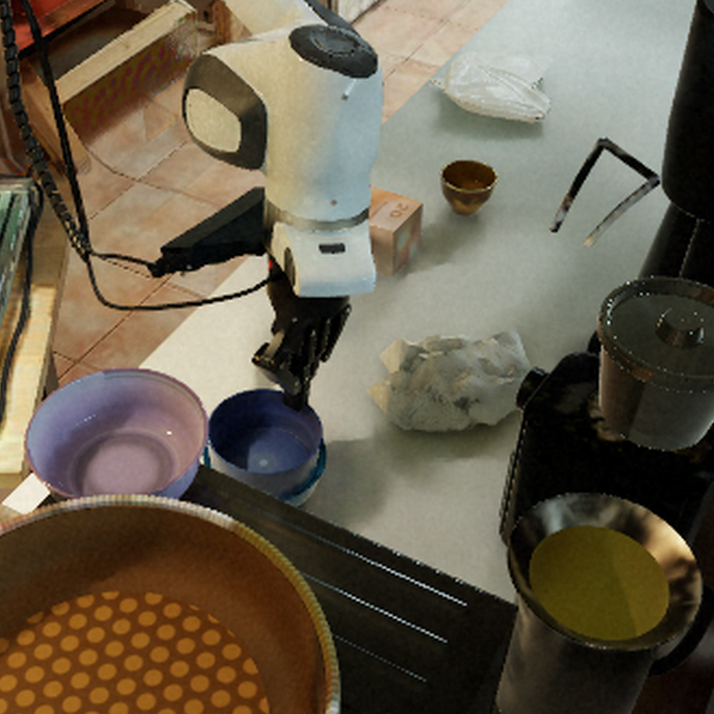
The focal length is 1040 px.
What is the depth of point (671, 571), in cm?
73.5
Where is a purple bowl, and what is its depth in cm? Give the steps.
Position in the image: (163, 422)
Opposite edges: (24, 437), (208, 430)
Apparent span = √((208 - 24)² + (437 - 430)²) = 184 px
Real span ≈ 11.7 cm
Distance from the camera = focal length · real span / apparent span = 1040 · 11.7 / 184 = 66.1 cm
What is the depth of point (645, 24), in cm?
172.1
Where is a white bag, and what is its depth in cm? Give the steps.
Position in the image: (504, 83)
Opposite edges: (430, 81), (535, 88)
Apparent span = √((535 - 430)² + (88 - 81)²) = 105 px
Real span ≈ 15.7 cm
Distance from the camera = focal length · real span / apparent span = 1040 · 15.7 / 105 = 155.5 cm
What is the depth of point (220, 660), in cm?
58.4
